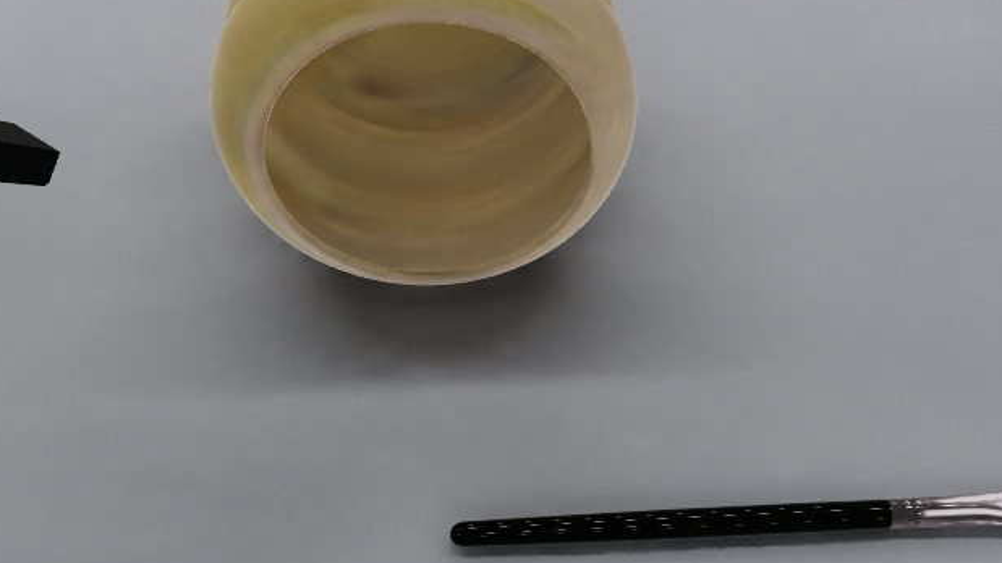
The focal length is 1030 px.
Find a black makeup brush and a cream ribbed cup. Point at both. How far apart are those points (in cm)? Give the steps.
Black makeup brush: pixel (993, 507), depth ≈ 23.6 cm
Cream ribbed cup: pixel (428, 112), depth ≈ 33.8 cm
Offset across the image ≈ 17.9 cm
Depth offset = 33.8 - 23.6 = 10.2 cm
Distance = √(offset across the image² + depth offset²) = √(17.9² + 10.2²) = 20.6 cm
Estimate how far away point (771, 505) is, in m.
0.23
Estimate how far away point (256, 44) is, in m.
0.22
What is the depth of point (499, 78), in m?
0.34
